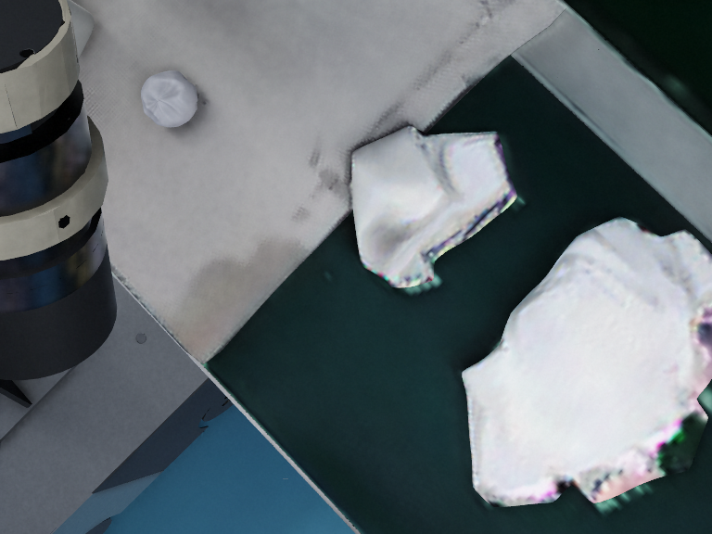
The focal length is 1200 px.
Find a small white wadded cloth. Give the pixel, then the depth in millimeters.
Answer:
(171, 110), 835 millimeters

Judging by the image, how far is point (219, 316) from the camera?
855 mm

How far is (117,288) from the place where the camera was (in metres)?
1.376

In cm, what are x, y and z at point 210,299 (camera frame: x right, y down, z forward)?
(-10.3, 2.3, 85.7)

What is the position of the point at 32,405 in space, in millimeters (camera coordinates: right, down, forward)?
(-369, 158, 1377)

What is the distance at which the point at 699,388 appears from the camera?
788mm

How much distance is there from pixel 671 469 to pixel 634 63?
0.908 ft

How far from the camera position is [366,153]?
2.732 feet

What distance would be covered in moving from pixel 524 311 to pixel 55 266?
49.0 cm

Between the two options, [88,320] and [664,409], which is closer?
[88,320]

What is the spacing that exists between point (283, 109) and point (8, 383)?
66.6cm

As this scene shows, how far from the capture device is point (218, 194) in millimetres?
860

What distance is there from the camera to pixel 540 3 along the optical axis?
82.4cm

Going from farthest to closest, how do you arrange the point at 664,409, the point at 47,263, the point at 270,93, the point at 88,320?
the point at 270,93, the point at 664,409, the point at 88,320, the point at 47,263

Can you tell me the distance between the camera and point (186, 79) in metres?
0.857

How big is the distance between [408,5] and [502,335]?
0.784ft

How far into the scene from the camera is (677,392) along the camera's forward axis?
2.588 ft

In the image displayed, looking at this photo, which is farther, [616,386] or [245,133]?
[245,133]
